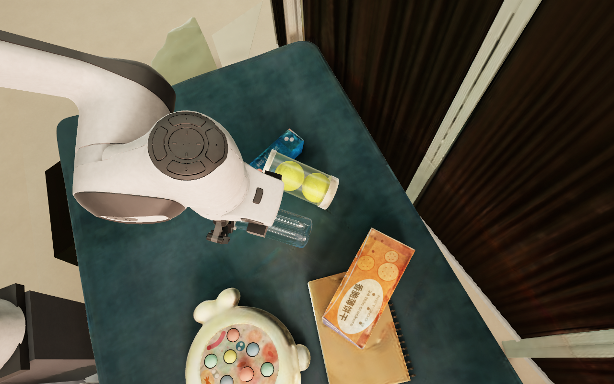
Q: How far apart are the orange cookie box at <371, 292> and the point at <593, 167> in real space, point to point?
[A] 99.9 cm [B] 47.0 cm
A: [B] 47.0 cm
Q: depth from camera for the orange cookie box at <371, 292>
[A] 43.9 cm [B] 29.1 cm [C] 66.2 cm
A: [C] 66.2 cm
Q: the depth at the point at <441, 113>?
[A] 22.7 cm [B] 46.4 cm [C] 95.0 cm [D] 194.3 cm
A: [C] 95.0 cm
Q: Estimate the camera's range to the point at <4, 320>.
[A] 67.0 cm [B] 17.7 cm [C] 34.5 cm [D] 130.2 cm
A: [A] 67.0 cm
Q: Could you estimate how far the point at <607, 137> is from the camera?
[A] 239.5 cm [B] 121.7 cm [C] 61.8 cm [D] 31.4 cm
A: [C] 61.8 cm
Q: What's the distance to the point at <25, 302> from the camera position?
[A] 73.9 cm [B] 144.8 cm
A: [A] 73.9 cm
Q: What is the Euclidean distance between the point at <607, 137> and the point at <102, 147>?
[A] 76.2 cm [B] 144.1 cm
A: [A] 76.2 cm
Q: Give me the difference in range between the point at <603, 270> and the point at <102, 147>, the first being farther.
[A] 20.3 cm [B] 10.2 cm [C] 80.8 cm [D] 40.5 cm
A: [D] 40.5 cm
